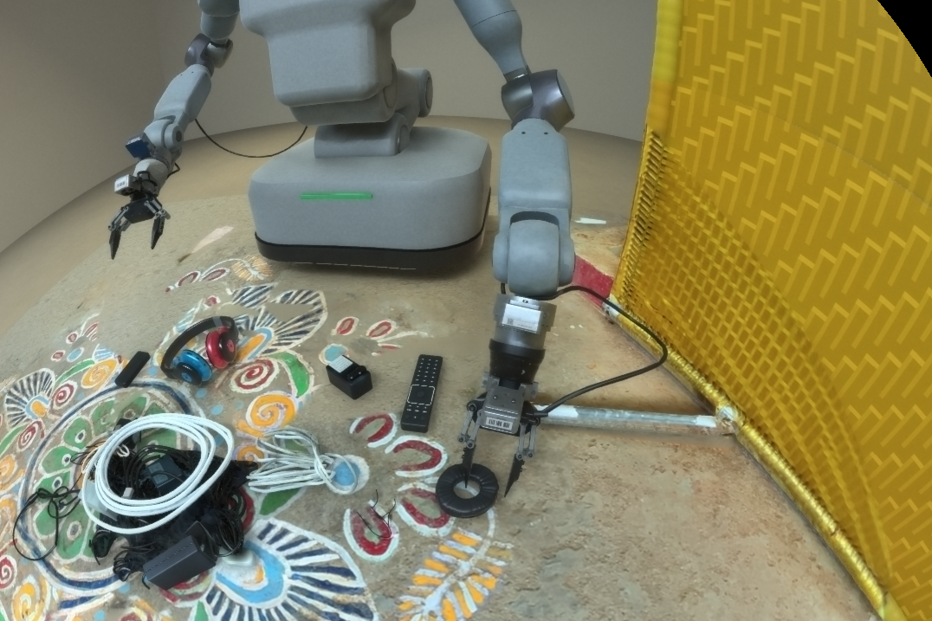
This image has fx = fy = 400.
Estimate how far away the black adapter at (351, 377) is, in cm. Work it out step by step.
Actual span: about 8.1 cm
Endpoints: (330, 362), (369, 390)
Apparent span = sqrt((369 - 330)^2 + (390 - 362)^2) = 48 px
Distance from the camera = focal length * actual span / apparent span = 400 * 8.1 / 48 = 67.5 cm
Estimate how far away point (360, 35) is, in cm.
49.0
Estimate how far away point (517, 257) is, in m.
0.418
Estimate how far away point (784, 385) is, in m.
0.447
